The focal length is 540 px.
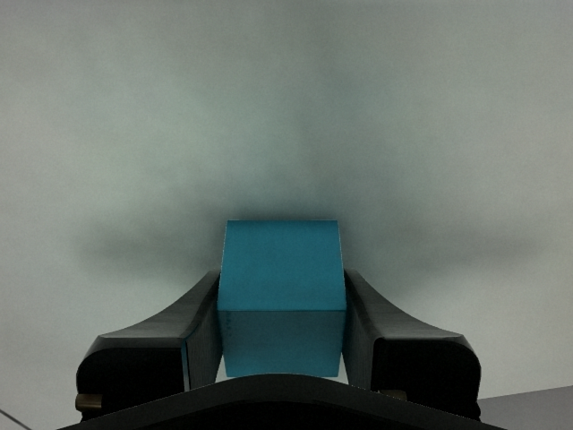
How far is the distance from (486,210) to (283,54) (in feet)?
0.301

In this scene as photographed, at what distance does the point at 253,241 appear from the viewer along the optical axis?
0.181 m

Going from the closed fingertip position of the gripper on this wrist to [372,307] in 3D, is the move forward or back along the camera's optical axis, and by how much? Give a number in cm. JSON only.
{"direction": "back", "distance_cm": 4.1}

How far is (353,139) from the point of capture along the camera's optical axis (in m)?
0.166

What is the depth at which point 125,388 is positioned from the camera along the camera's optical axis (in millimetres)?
120

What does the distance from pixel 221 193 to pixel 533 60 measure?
10.2 cm

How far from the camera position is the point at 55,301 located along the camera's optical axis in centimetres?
22.1

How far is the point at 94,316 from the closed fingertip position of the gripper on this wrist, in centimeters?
8.9

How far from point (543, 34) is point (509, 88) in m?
0.017

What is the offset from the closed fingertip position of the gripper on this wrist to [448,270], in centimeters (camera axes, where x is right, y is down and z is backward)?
(6.4, -0.7, -1.5)

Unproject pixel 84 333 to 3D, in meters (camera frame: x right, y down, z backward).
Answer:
(-0.089, 0.053, -0.237)

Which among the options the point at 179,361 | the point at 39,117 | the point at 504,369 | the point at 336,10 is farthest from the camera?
the point at 504,369

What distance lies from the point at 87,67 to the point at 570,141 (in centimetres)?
14.6

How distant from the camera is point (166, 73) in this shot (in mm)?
150

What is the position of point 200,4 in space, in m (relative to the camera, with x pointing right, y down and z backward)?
(-0.022, -0.054, -0.137)

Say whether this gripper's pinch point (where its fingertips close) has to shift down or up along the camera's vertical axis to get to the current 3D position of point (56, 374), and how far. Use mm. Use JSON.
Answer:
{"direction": "down", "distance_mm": 49}

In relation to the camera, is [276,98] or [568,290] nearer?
[276,98]

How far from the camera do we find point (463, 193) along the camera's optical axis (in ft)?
0.593

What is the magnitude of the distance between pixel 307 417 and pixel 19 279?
0.159 meters

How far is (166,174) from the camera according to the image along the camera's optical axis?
17.5 centimetres

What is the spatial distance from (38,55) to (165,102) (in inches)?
1.41

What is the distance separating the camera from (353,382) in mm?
159

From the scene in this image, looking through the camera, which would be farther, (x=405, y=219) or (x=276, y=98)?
(x=405, y=219)

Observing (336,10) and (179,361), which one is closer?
(179,361)

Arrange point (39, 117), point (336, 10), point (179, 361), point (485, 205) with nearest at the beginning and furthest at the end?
point (179, 361) < point (336, 10) < point (39, 117) < point (485, 205)

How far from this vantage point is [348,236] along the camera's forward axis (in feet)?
0.640

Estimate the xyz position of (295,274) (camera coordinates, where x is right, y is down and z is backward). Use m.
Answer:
(0.003, 0.019, -0.170)
